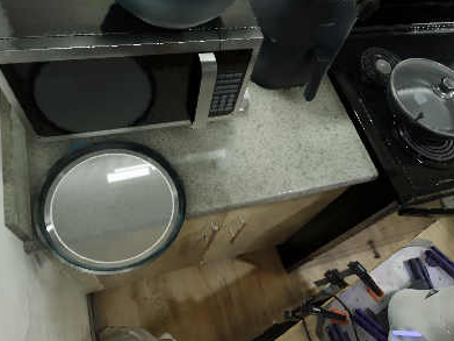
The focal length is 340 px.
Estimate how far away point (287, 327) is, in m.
1.460
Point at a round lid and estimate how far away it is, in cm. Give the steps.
Pixel: (129, 199)
Endpoints: (33, 207), (185, 207)
Span in pixels = 185 - 33 = 152 px
Real span: about 30.9 cm
Distance from the camera = focal length * real span / span in pixels = 340 * 30.9 / 152 = 69.1 cm
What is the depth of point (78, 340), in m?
1.030
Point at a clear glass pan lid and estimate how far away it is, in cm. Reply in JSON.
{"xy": [434, 85], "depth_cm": 89.0}
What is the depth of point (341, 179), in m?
0.885
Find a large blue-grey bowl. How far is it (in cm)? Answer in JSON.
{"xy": [180, 7], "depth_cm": 50.2}
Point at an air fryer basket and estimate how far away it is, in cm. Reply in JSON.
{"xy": [283, 64], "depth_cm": 89.0}
